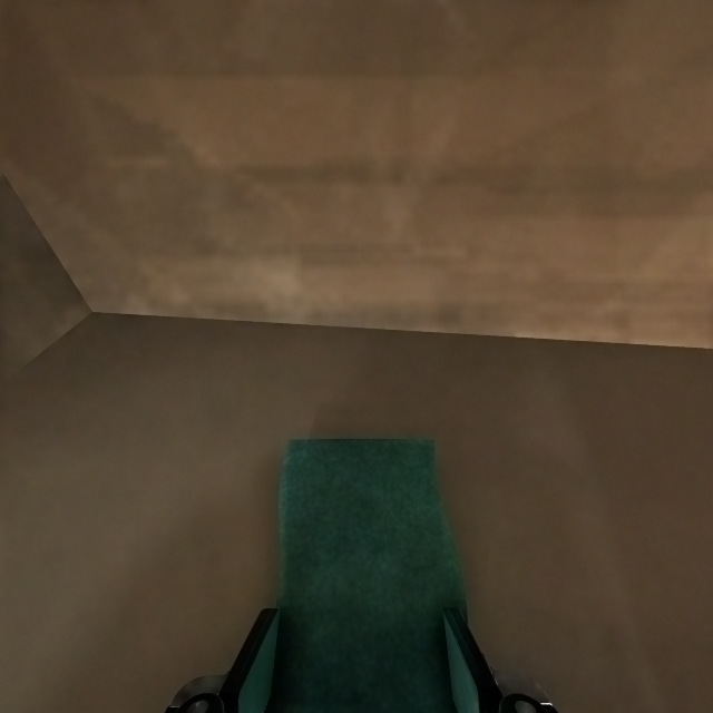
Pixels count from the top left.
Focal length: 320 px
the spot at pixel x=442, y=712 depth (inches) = 4.1
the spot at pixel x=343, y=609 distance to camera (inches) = 4.7
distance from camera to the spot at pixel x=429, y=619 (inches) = 4.6
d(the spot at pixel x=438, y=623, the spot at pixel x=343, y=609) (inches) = 1.4
